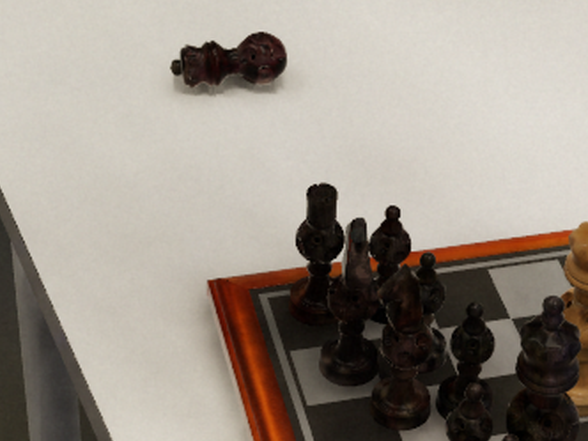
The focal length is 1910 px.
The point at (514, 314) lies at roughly 99.3 centimeters from the camera.
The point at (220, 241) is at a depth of 106.3 centimeters.
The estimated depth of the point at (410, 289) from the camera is 88.5 centimeters.
